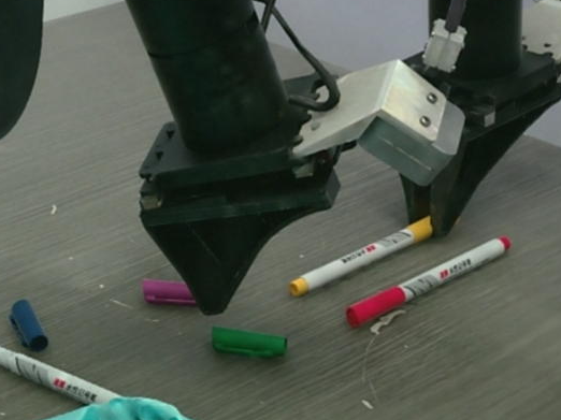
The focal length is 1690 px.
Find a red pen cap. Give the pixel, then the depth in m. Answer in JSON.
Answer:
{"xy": [392, 295], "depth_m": 0.959}

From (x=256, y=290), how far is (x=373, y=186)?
0.559 feet

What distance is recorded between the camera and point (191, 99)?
0.804 meters

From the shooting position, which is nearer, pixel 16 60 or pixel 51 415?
pixel 16 60

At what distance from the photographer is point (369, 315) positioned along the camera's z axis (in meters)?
0.944

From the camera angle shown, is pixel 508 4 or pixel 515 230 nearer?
pixel 508 4

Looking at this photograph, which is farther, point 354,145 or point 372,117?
point 354,145

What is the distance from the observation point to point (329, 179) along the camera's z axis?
813 mm

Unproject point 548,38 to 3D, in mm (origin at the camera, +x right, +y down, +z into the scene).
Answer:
(168, -108, 1056)

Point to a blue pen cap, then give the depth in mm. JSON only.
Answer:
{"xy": [40, 342], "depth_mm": 919}

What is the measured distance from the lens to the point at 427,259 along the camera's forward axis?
3.366ft

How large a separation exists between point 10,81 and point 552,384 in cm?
44.1

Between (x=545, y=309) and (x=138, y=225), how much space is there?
26.2 centimetres

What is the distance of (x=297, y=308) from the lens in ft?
3.166

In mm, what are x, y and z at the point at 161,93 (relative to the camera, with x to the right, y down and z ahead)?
(-90, -88, 1271)

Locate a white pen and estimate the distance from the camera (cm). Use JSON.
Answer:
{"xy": [473, 261], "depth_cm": 100.7}

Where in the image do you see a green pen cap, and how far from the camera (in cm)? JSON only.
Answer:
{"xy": [233, 343], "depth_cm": 91.2}

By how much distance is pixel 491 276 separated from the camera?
39.64 inches

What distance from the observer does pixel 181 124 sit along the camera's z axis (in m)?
0.822

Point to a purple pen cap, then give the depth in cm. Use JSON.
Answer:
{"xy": [172, 293], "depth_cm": 96.1}

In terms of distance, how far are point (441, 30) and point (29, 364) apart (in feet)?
0.908

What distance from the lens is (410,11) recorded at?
4.419 ft
